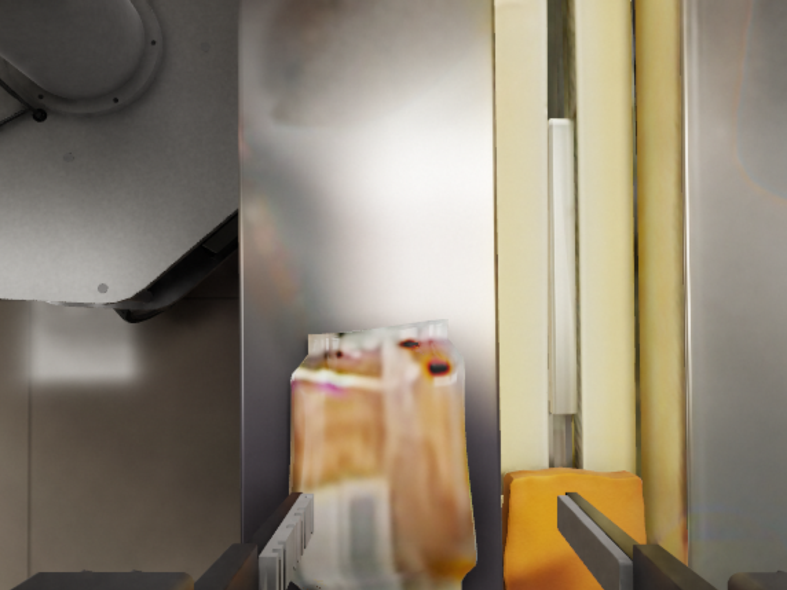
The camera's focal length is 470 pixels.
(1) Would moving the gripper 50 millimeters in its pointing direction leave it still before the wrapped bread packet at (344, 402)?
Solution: No
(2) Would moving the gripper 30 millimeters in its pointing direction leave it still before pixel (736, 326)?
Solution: Yes
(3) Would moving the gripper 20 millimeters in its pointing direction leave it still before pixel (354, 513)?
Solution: Yes
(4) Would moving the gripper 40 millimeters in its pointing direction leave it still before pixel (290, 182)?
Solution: Yes
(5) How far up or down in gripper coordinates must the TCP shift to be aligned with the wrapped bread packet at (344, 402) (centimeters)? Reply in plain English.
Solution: In the gripper's own frame, the vertical correction needed to align with the wrapped bread packet at (344, 402) is 3 centimeters up.
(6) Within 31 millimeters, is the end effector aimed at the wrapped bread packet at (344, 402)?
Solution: No
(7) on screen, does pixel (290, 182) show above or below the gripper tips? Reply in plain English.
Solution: Pixel (290, 182) appears above the gripper tips in the shot.
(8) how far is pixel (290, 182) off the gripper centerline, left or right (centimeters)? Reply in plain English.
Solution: The side-to-side move that centers the gripper on pixel (290, 182) is 6 centimeters left.
